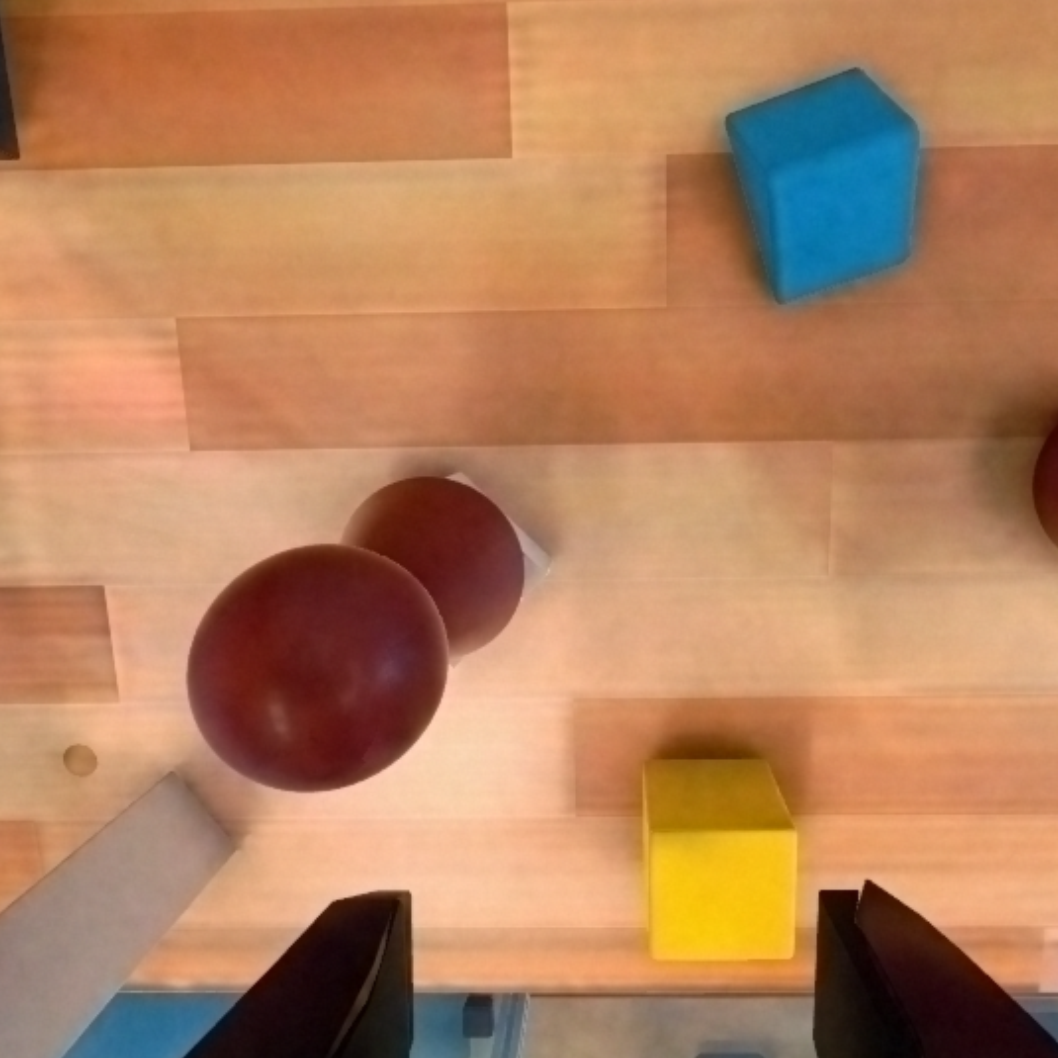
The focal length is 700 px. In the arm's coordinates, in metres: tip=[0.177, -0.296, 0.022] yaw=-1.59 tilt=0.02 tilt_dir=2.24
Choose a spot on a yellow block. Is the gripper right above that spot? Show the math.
Yellow block: pixel (748, 882)
Where the gripper would land: (615, 719)
Offset right in the image ≈ 0.026 m
Offset up in the image ≈ -0.020 m
Image right, in the arm's axes = (cos(yaw), sin(yaw)) = (cos(-1.59), sin(-1.59)) = (-0.019, -1.000)
Image up, in the arm's axes = (-sin(yaw), cos(yaw)) = (1.000, -0.019)
Move = offset right × image right + offset up × image up = 0.026 × (-0.019, -1.000) + (-0.020) × (1.000, -0.019) = (-0.020, -0.026) m
Target = tip + move = (0.177, -0.296) + (-0.020, -0.026) = (0.157, -0.322) m
Length of the move = √((-0.020)² + (-0.026)²) = 0.033 m
Lined up (within 0.02 m)? 0.033 ≥ 0.02, so no
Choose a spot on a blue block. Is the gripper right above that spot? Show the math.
Blue block: pixel (811, 145)
Where the gripper would land: (615, 719)
Offset right in the image ≈ 0.036 m
Offset up in the image ≈ 0.121 m
Image right, in the arm's axes = (cos(yaw), sin(yaw)) = (cos(-1.59), sin(-1.59)) = (-0.019, -1.000)
Image up, in the arm's axes = (-sin(yaw), cos(yaw)) = (1.000, -0.019)
Move = offset right × image right + offset up × image up = 0.036 × (-0.019, -1.000) + 0.121 × (1.000, -0.019) = (0.120, -0.038) m
Target = tip + move = (0.177, -0.296) + (0.120, -0.038) = (0.297, -0.334) m
Length of the move = √(0.120² + (-0.038)²) = 0.126 m
Lined up (within 0.02 m)? 0.126 ≥ 0.02, so no
